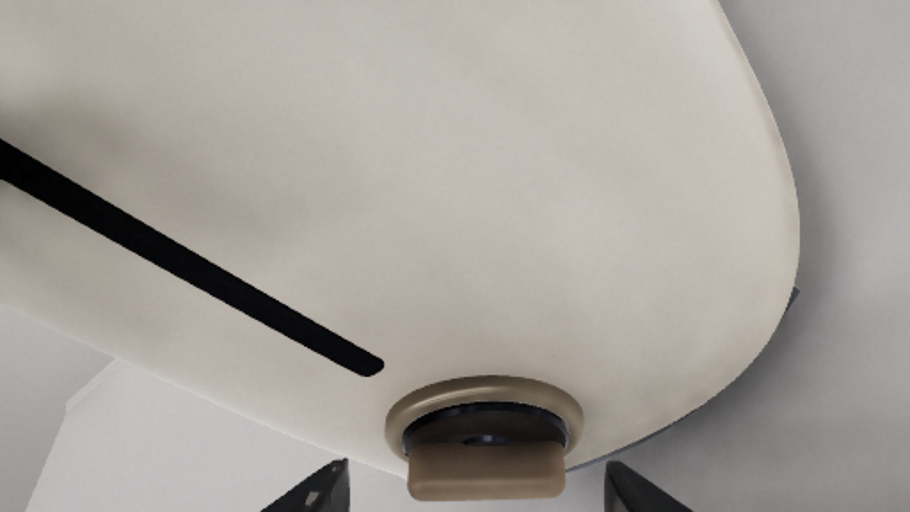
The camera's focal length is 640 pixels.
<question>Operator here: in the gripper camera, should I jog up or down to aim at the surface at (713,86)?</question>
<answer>up</answer>
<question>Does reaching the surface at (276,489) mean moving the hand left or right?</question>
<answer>left</answer>
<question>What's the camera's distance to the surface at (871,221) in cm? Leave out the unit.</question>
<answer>14.0</answer>
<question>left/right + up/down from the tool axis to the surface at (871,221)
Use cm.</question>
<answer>right 8.7, then up 4.4</answer>
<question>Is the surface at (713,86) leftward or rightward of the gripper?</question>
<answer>right</answer>
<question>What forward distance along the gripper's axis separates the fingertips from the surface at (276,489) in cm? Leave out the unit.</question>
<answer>13.0</answer>
